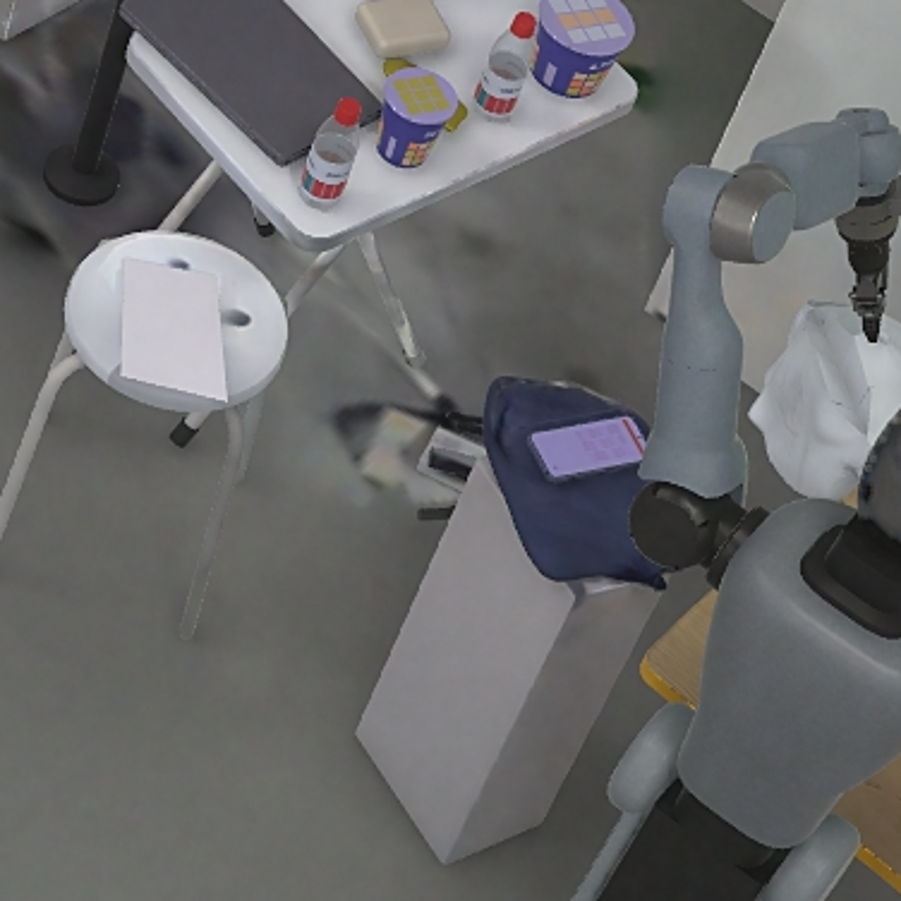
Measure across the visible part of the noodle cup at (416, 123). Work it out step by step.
Real span ≈ 13.1 cm
Edge pixels: (410, 167), (424, 70)
Span in the image = √((424 - 410)² + (167 - 70)²) = 98 px
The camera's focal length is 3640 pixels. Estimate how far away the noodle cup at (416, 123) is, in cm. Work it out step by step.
Depth = focal length × real span / span in the image = 3640 × 13.1 / 98 = 486.6 cm
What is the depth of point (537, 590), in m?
4.641
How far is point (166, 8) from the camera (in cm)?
490.6
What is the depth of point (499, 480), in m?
4.659
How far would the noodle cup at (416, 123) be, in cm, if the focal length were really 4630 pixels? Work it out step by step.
Depth = focal length × real span / span in the image = 4630 × 13.1 / 98 = 618.9 cm
